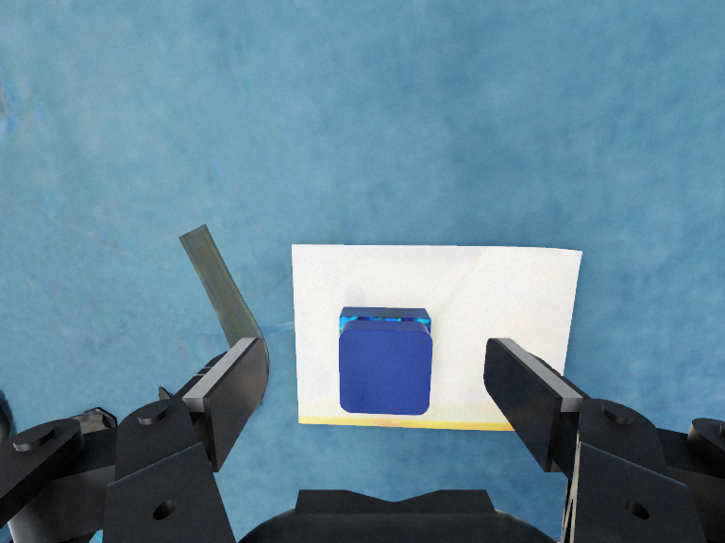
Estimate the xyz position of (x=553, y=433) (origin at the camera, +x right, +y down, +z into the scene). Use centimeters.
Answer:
(4.8, 4.1, 6.9)

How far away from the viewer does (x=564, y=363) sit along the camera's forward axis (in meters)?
0.214

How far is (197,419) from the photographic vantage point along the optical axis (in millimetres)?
65

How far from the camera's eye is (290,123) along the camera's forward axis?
19.1 cm

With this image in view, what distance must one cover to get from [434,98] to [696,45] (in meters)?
0.165

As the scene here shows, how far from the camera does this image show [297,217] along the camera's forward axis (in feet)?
0.664

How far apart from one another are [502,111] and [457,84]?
0.117 ft

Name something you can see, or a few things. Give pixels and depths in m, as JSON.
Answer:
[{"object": "blue box", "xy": [398, 354], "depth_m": 0.171}]

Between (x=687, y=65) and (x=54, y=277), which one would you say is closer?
(x=687, y=65)

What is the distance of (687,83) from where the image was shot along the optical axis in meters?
0.176

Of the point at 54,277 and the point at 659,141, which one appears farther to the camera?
the point at 54,277

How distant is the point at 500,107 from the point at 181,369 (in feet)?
1.040

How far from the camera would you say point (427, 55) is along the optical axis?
0.588ft

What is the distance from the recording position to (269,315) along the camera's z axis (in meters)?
0.217

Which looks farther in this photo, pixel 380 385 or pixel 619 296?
pixel 619 296

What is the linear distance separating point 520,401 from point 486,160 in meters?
0.164

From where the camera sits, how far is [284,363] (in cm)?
22.5

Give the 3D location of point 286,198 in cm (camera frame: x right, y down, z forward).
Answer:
(-5.6, -5.4, 20.0)
